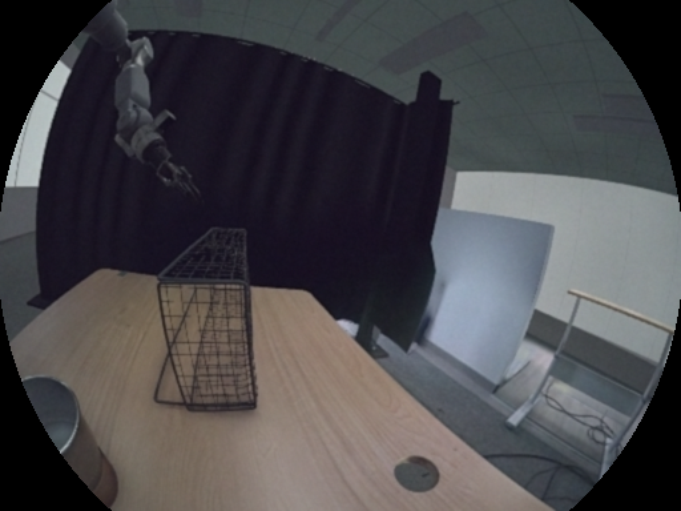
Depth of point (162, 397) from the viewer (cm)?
17
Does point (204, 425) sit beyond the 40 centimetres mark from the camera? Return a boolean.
false
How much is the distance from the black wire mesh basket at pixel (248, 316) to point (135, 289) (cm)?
41
